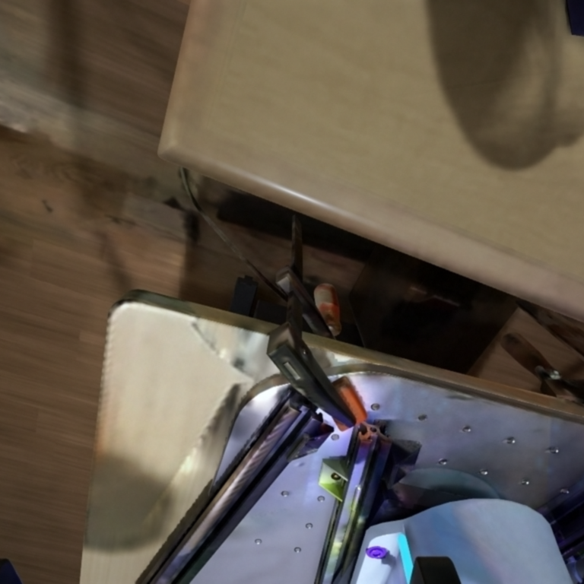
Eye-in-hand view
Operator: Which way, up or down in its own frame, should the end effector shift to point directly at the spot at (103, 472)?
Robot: down
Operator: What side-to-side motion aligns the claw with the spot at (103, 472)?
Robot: left by 0.158 m
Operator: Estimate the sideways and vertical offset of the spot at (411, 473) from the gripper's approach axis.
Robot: right by 0.128 m / down by 0.192 m
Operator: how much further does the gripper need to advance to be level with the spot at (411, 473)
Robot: approximately 0.170 m
